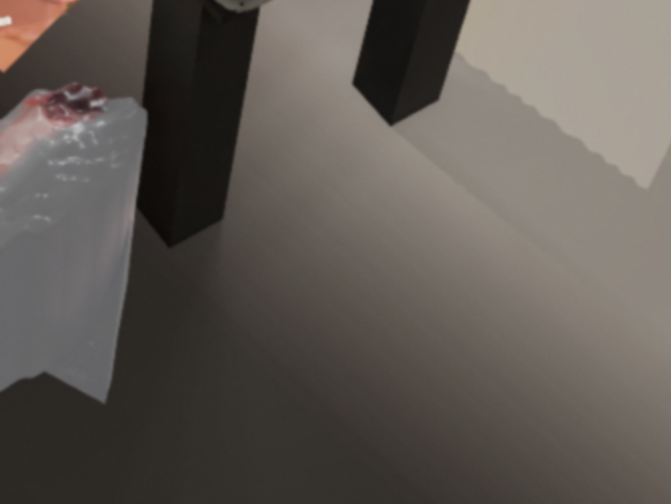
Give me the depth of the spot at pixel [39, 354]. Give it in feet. 12.5 ft
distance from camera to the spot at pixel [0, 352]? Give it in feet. 12.2 ft
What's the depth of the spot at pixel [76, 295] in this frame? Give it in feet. 12.3 ft
